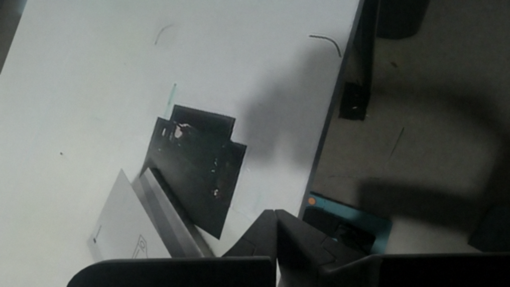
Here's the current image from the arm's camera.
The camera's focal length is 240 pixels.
Estimate the left/right move needed to align the gripper with the spot at pixel x=286, y=88. (in mm)
33mm to the right
What is the forward (approach-axis) distance from the jaw tips to the spot at pixel x=244, y=45? (in mm)
228mm
Tool tip moves 270mm along its heading. Still short of the spot at pixel x=286, y=88 afterwards? Yes or no?
no
What's the spacing between the jaw tips and the spot at pixel x=173, y=182? (in mm)
241mm
Which way and how far, horizontally and vertically, to line the fingers up with the spot at pixel x=244, y=45? (in mm)
16mm to the left; 124mm up
